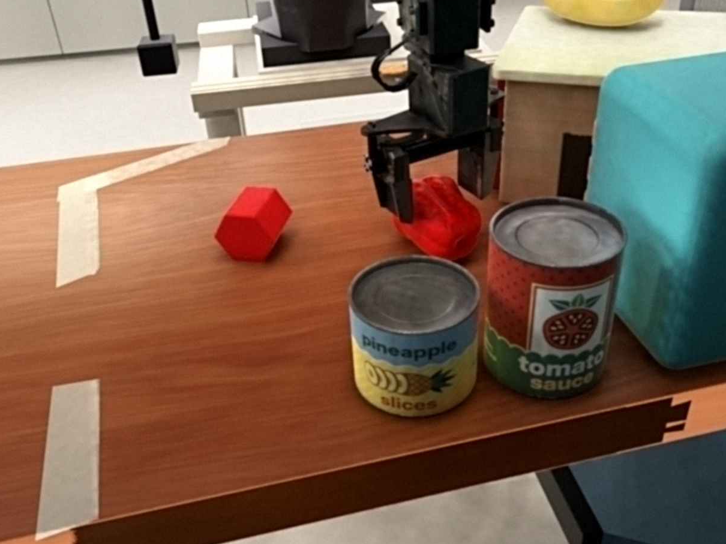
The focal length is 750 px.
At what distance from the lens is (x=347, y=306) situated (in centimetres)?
46.3

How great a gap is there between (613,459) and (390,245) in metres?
0.372

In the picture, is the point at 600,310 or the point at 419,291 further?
the point at 419,291

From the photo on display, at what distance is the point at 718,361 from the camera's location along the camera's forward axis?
0.405 m

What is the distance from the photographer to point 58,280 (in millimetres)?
504

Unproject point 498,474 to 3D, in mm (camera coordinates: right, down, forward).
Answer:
(72, 107, 397)

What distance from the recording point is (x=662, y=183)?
0.358 m

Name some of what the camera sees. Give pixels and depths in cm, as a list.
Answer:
- red hexagonal block [239,237]: 49.9 cm

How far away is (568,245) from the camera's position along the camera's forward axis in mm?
363

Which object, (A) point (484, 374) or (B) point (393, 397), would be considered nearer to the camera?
(B) point (393, 397)

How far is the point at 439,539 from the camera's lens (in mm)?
1185

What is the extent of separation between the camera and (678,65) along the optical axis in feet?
1.276

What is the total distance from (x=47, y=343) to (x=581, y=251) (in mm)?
311

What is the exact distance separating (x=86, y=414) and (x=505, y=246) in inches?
9.23

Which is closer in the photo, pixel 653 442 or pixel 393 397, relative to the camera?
pixel 393 397

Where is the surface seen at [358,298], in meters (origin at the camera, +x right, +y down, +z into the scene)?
(-0.002, 0.013, 0.381)

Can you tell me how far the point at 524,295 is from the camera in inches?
14.07

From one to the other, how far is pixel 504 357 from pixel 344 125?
0.362 metres
